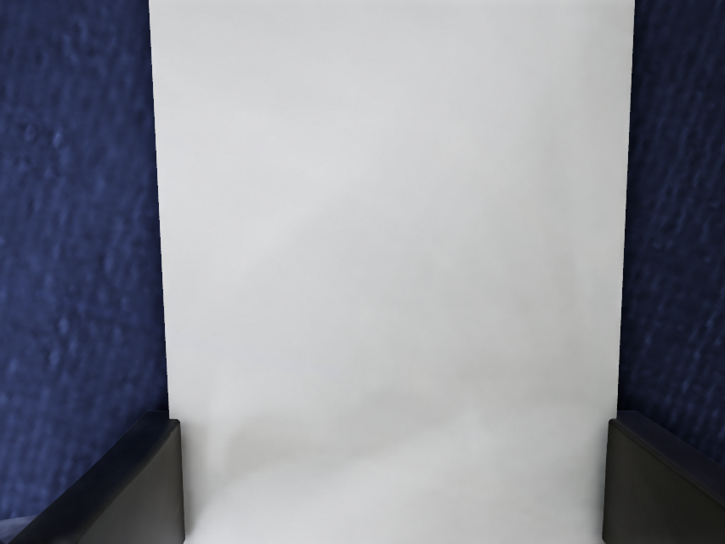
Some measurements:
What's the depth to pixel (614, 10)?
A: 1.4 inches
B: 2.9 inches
B
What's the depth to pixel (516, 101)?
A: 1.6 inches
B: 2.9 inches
B
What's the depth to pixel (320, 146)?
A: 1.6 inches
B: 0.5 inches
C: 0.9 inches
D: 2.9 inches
D
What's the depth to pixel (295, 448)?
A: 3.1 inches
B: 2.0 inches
A
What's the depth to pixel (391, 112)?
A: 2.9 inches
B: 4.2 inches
A
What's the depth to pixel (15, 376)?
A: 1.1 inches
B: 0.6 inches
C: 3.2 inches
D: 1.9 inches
C
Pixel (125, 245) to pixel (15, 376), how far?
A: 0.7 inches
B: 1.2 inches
B
